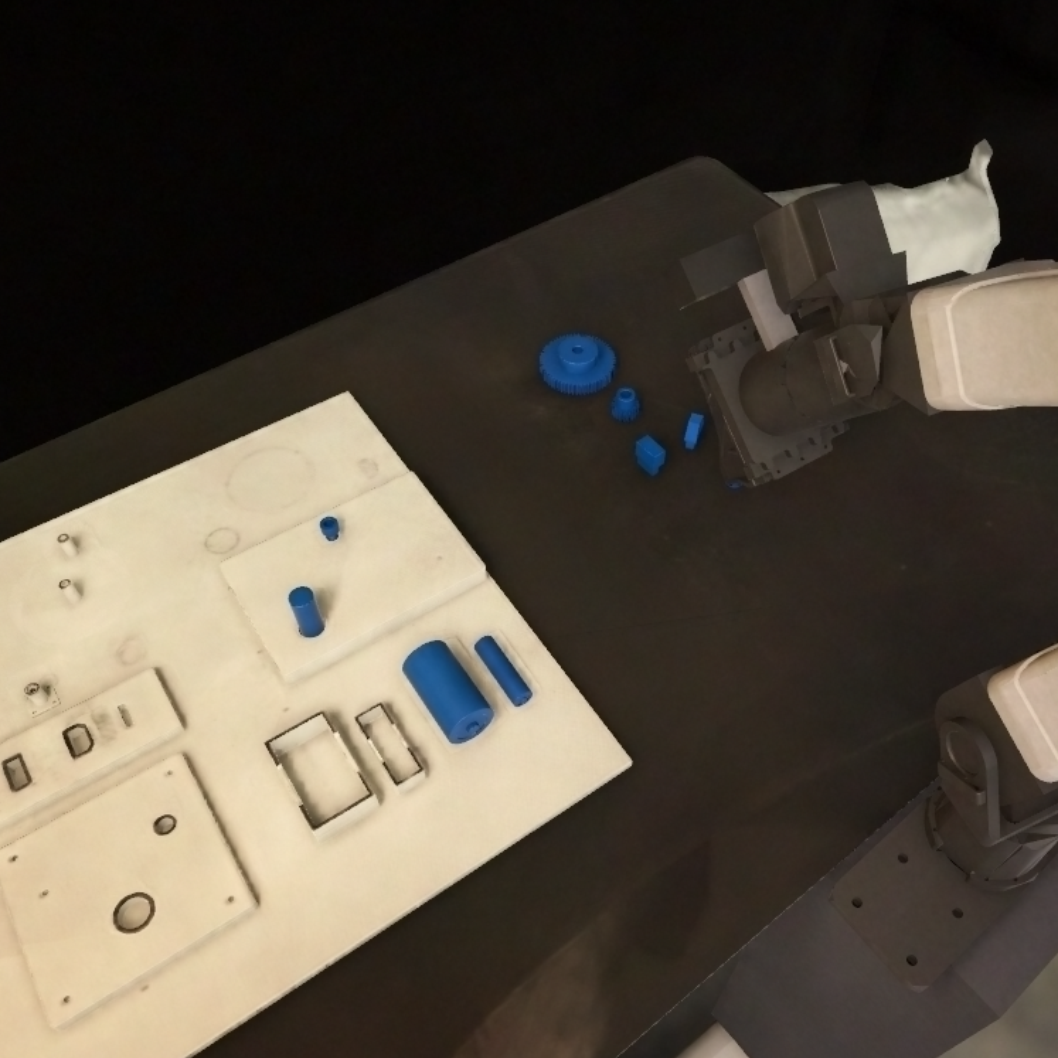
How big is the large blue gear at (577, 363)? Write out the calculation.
True size ≈ 6.2 cm
Edge pixels: (539, 363), (616, 363)
Apparent size = 616 - 539 = 77 px
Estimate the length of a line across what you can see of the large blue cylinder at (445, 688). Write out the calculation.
True size ≈ 6.6 cm
Edge pixels: (418, 647), (477, 734)
Apparent size = sqrt((477 - 418)^2 + (734 - 647)^2) = 105 px
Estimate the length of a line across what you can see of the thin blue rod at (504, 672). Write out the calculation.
True size ≈ 5.2 cm
Edge pixels: (480, 638), (525, 702)
Apparent size = sqrt((525 - 480)^2 + (702 - 638)^2) = 78 px
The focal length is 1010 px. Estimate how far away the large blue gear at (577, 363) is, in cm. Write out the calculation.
Distance = focal length * true size / apparent size = 1010 * 6.2 / 77 = 81.3 cm
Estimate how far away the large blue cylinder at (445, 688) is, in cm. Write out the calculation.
Distance = focal length * true size / apparent size = 1010 * 6.6 / 105 = 63.5 cm
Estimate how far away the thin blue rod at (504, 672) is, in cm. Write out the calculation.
Distance = focal length * true size / apparent size = 1010 * 5.2 / 78 = 67.3 cm
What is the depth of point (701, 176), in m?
1.013
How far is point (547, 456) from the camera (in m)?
0.783
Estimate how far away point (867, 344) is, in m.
0.481
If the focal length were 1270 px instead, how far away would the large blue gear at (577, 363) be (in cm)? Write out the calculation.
Distance = focal length * true size / apparent size = 1270 * 6.2 / 77 = 102.3 cm
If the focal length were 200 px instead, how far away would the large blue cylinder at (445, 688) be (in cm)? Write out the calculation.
Distance = focal length * true size / apparent size = 200 * 6.6 / 105 = 12.6 cm
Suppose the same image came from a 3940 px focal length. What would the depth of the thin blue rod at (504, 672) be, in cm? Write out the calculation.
Distance = focal length * true size / apparent size = 3940 * 5.2 / 78 = 262.7 cm
